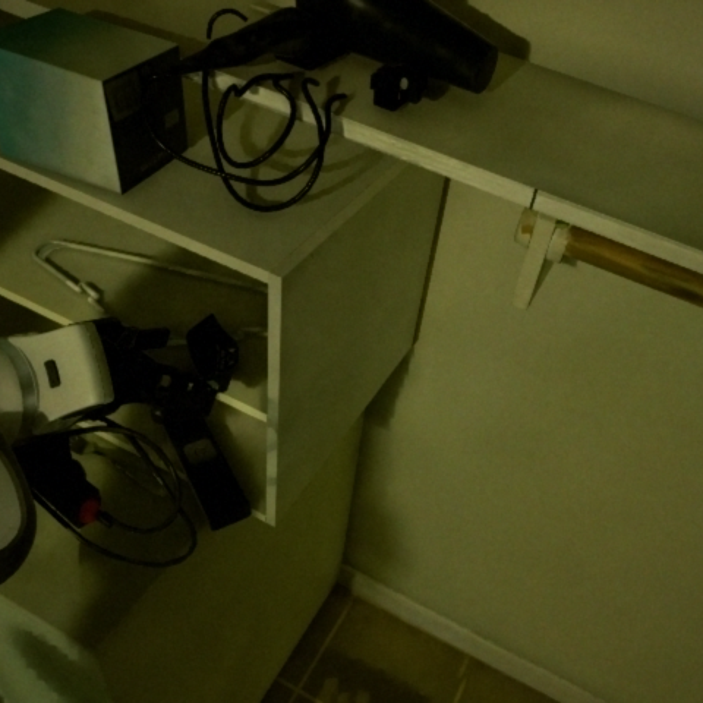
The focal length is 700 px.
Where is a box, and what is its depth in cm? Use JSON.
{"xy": [40, 72], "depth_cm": 58.9}
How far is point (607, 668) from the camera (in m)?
1.43
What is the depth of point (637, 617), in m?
1.30
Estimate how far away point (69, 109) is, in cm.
60.3
